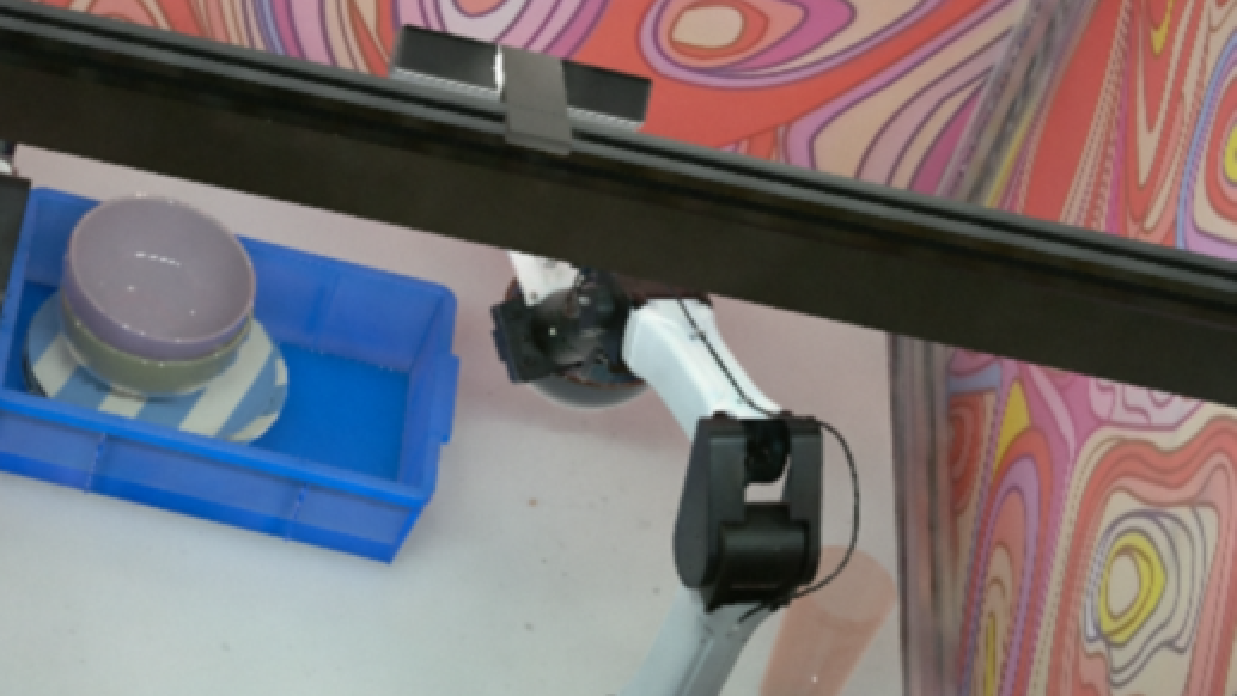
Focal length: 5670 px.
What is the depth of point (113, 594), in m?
4.417
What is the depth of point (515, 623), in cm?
450.7
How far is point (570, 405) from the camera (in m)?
4.493
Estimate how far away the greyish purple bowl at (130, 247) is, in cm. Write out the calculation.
Real size ≈ 15.5 cm
Opposite edges: (71, 236), (243, 322)
Size in pixels = √((243 - 71)² + (322 - 236)²) = 192 px
Distance = focal length · real size / size in pixels = 5670 · 15.5 / 192 = 457.7 cm
